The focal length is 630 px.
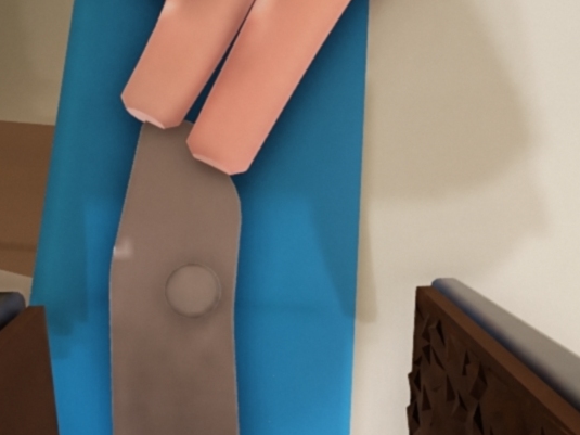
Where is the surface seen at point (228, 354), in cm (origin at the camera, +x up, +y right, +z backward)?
(-2.4, -1.1, -11.0)

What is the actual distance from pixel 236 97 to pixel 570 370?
83 mm

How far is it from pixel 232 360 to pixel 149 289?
0.020m

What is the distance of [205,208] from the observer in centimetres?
11.8

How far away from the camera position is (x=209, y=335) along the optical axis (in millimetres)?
111

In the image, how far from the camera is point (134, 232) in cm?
11.5

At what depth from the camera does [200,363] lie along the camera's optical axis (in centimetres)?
10.9

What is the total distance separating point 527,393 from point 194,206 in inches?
3.09

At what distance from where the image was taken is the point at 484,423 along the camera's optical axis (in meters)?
0.059

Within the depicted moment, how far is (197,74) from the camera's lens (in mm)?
121

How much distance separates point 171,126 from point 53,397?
2.29 inches

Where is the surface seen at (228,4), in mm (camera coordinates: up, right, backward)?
(40, -12, -125)

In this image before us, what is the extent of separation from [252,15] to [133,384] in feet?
0.238

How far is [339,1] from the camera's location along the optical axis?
12.8 centimetres

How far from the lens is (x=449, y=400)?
67 millimetres

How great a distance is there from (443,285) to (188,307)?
0.049m

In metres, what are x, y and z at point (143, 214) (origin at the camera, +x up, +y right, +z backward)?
(0.000, -0.027, -0.116)

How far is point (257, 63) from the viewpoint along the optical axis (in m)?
0.121
